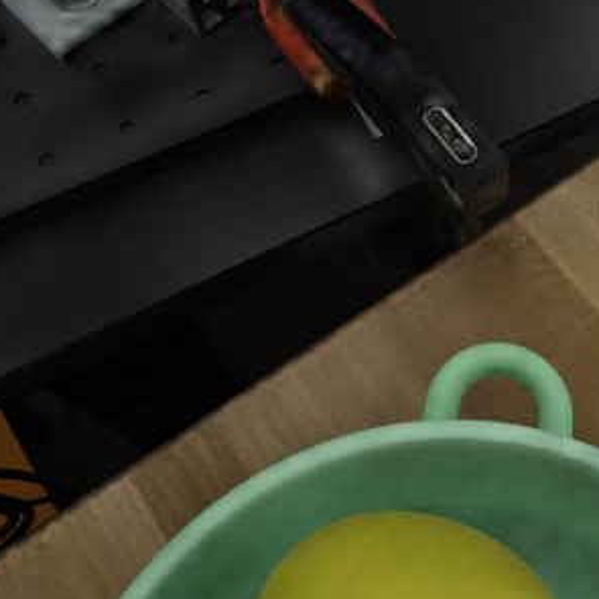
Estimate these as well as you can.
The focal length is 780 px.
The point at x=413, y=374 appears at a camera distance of 9 inches.
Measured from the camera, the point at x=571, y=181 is 9 inches away.
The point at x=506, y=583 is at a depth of 5 inches.
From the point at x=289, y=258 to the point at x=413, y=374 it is 2 inches.
